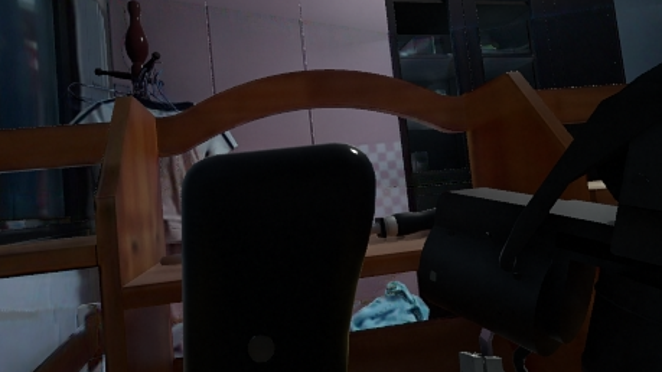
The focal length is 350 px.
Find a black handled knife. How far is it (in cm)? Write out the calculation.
Location: (289, 346)
Opposite edges: (183, 315), (351, 315)
Apparent size = 351 − 183 = 168 px
Real size ≈ 2.6 cm
Depth = focal length × real size / apparent size = 350 × 2.6 / 168 = 5.4 cm
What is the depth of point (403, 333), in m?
0.367
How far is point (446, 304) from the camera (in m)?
0.190
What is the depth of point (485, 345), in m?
0.226
